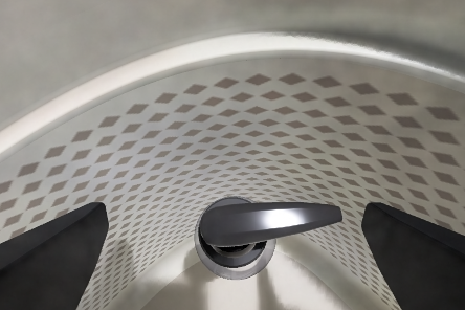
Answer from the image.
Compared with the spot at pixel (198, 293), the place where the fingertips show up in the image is higher.
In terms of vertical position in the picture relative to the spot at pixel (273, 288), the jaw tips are further up.
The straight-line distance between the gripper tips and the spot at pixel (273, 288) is 0.140 m.
